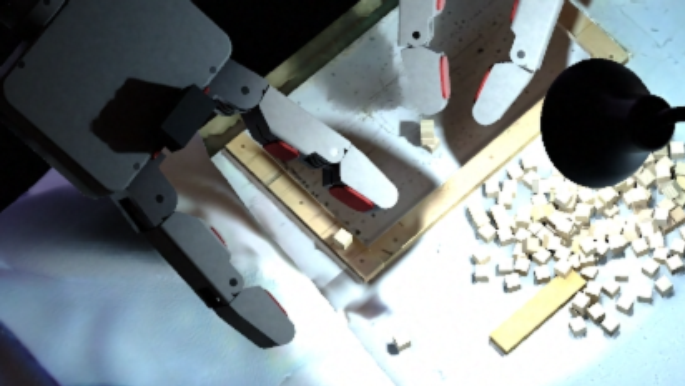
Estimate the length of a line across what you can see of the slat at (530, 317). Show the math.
Real size ≈ 8.1 cm
Edges: (497, 346), (578, 275)
Size in pixels = √((578 - 497)² + (346 - 275)²) = 108 px
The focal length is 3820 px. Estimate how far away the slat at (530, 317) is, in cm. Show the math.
Depth = focal length × real size / size in pixels = 3820 × 8.1 / 108 = 286.5 cm
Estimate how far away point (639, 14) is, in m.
2.89
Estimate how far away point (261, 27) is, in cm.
351.3
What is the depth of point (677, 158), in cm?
283.8
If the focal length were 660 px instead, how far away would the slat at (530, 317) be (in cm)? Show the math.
Depth = focal length × real size / size in pixels = 660 × 8.1 / 108 = 49.5 cm
